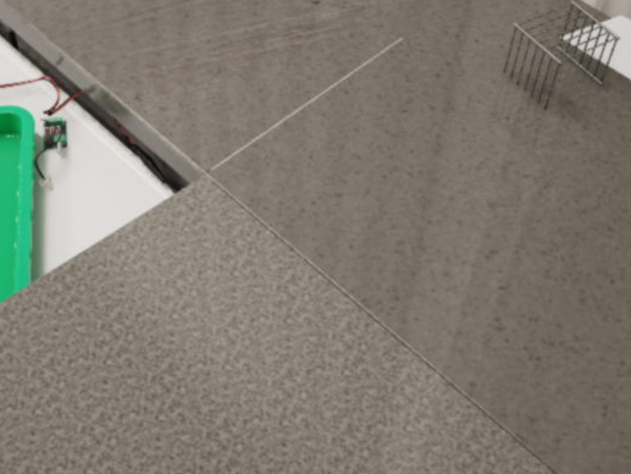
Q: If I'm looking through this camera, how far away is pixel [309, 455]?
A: 33 in
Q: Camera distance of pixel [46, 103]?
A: 48 in
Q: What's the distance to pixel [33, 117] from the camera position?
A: 48 in
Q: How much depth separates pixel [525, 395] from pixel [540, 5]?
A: 15 in
